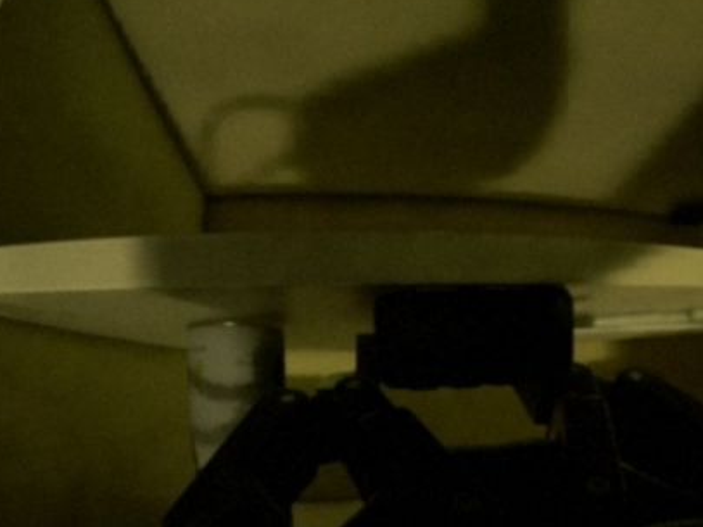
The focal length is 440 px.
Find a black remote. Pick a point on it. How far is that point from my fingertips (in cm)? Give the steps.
Where the fingertips would meet: pixel (441, 352), depth ≈ 17.1 cm
Black remote: pixel (413, 322), depth ≈ 10.8 cm
Ahead = object depth - fingertip depth = 10.8 - 17.1 = -6.3 cm
Right of the fingertips ≈ -1.7 cm
Down from the fingertips ≈ -1.4 cm
Straight-line distance = √(ahead² + right² + down²) = √((-6.3)² + (-1.7)² + (-1.4)²) = 6.7 cm
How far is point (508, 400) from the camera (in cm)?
50.9
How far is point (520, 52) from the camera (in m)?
0.257
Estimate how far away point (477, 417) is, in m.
0.501
